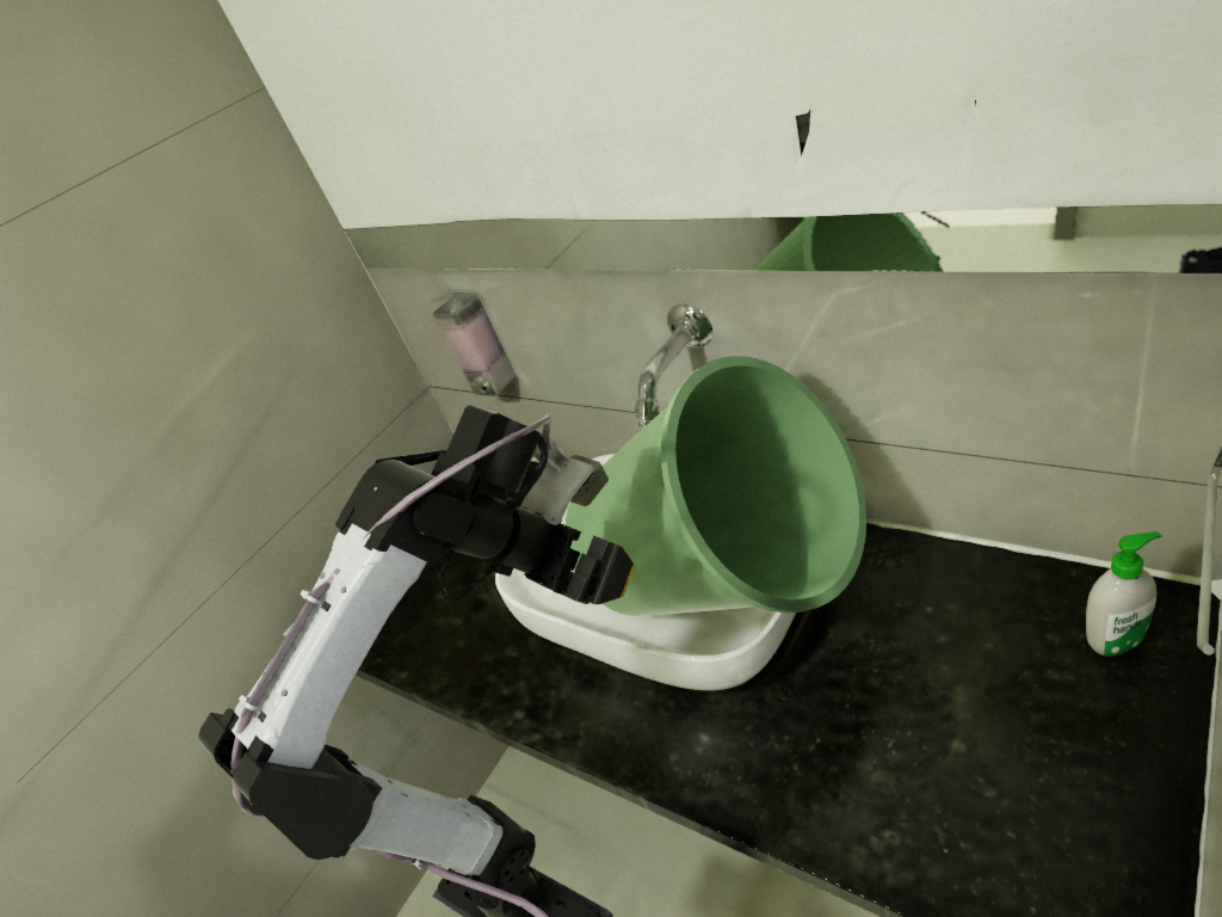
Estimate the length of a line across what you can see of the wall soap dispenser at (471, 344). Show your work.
Real span ≈ 8.0 cm
Edge pixels: (454, 353), (496, 333)
Span in the image = √((496 − 454)² + (353 − 333)²) = 47 px
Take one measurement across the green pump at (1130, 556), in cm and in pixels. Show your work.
Real span ≈ 5.5 cm
Edge pixels: (1119, 577), (1144, 532)
Span in the image = √((1144 − 1119)² + (577 − 532)²) = 51 px
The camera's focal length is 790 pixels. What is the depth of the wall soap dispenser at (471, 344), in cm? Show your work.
Depth = focal length × real span / span in the image = 790 × 8.0 / 47 = 134.5 cm
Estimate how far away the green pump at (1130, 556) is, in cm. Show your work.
Depth = focal length × real span / span in the image = 790 × 5.5 / 51 = 85.2 cm
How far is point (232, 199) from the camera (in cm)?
121.5
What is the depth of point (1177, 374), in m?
0.82
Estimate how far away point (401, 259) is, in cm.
135.0
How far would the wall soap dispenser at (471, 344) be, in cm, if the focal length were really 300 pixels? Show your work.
Depth = focal length × real span / span in the image = 300 × 8.0 / 47 = 51.1 cm
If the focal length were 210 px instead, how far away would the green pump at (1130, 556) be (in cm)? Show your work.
Depth = focal length × real span / span in the image = 210 × 5.5 / 51 = 22.6 cm
